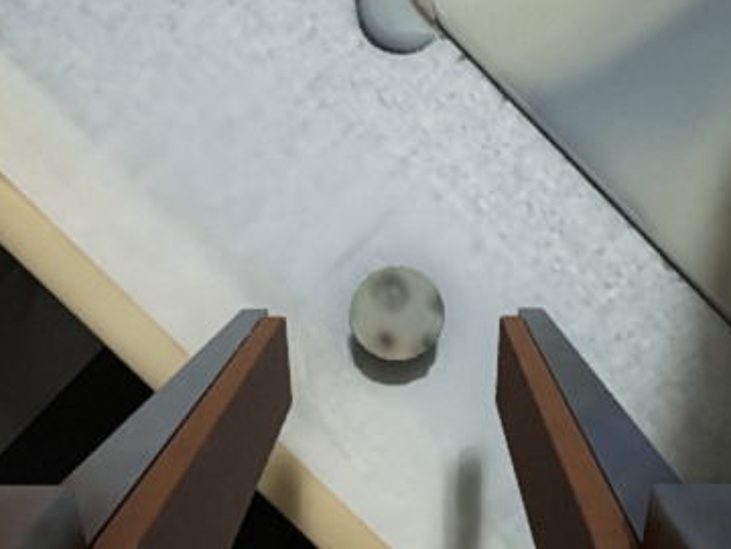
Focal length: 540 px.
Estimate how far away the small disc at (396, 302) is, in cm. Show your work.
Actual span ≈ 2.0 cm
Opposite edges: (396, 264), (396, 361)
Span in the image = 361 - 264 = 97 px
Distance from the camera = focal length × actual span / span in the image = 540 × 2.0 / 97 = 11.1 cm
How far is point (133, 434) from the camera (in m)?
0.050
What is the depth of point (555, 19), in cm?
11.9
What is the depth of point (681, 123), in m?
0.120
